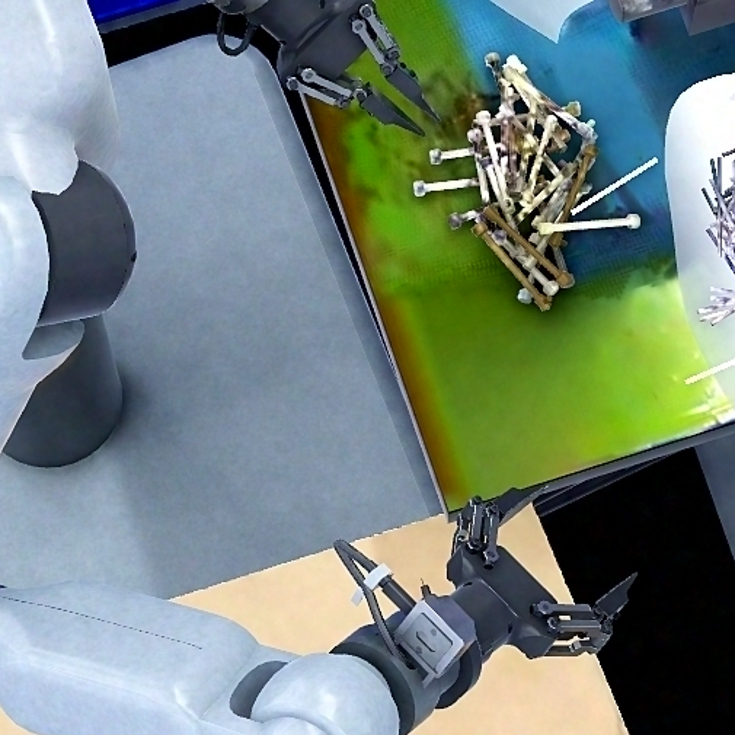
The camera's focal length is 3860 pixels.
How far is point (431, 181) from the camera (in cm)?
293.3
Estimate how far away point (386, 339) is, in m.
2.912
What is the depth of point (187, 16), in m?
3.845
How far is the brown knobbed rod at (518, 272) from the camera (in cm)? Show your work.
True size ≈ 8.3 cm
Edge pixels: (476, 225), (549, 307)
Size in the image = √((549 − 476)² + (307 − 225)²) = 110 px
Depth = focal length × true size ÷ size in the image = 3860 × 8.3 ÷ 110 = 291.3 cm
